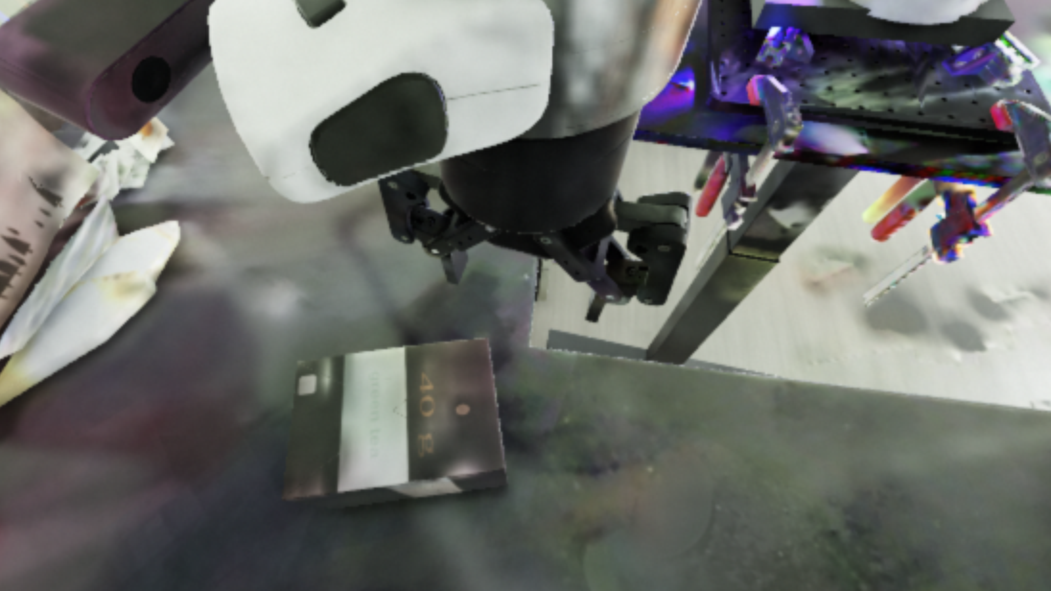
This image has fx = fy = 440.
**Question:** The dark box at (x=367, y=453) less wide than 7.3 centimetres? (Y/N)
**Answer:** N

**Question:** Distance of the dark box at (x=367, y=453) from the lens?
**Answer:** approx. 25.7 centimetres

